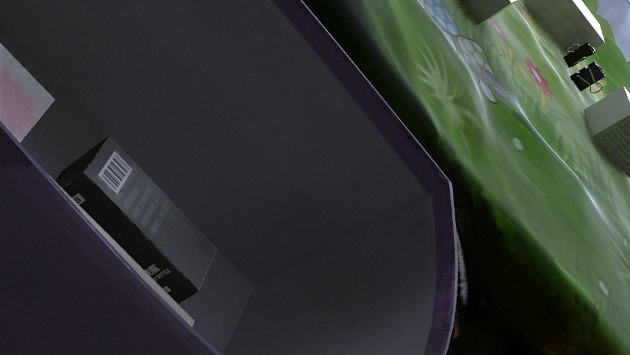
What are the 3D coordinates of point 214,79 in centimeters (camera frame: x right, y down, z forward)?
(-5.3, -5.1, 55.5)

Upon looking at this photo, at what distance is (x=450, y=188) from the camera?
557mm

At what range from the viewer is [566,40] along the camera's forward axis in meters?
1.006

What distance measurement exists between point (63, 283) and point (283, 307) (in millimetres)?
249

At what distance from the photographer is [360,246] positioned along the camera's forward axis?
0.571 m

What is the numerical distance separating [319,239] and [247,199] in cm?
4.6

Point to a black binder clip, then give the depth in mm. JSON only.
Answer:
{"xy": [587, 49], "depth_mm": 982}

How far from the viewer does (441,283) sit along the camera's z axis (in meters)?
0.510

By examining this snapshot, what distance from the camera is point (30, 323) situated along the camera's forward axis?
0.343 m

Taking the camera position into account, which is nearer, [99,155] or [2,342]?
[2,342]

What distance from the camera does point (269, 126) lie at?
1.849 ft

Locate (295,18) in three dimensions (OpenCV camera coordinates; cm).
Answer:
(-1.0, -8.0, 53.6)

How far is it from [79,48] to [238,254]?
0.146m

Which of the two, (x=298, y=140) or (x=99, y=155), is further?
(x=298, y=140)

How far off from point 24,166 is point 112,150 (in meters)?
0.204

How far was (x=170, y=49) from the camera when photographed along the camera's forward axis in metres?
0.549

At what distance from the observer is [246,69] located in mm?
550

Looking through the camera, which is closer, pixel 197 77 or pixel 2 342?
pixel 2 342
